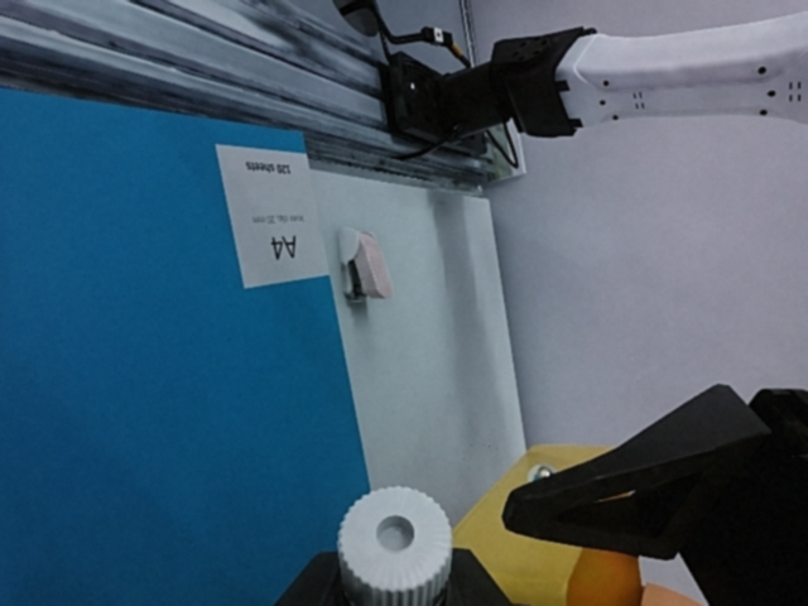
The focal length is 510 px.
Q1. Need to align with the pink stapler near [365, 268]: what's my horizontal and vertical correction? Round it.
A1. Roughly 3 centimetres left and 1 centimetre up.

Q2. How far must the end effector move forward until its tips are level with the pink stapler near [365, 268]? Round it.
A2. The pink stapler near [365, 268]: 31 centimetres.

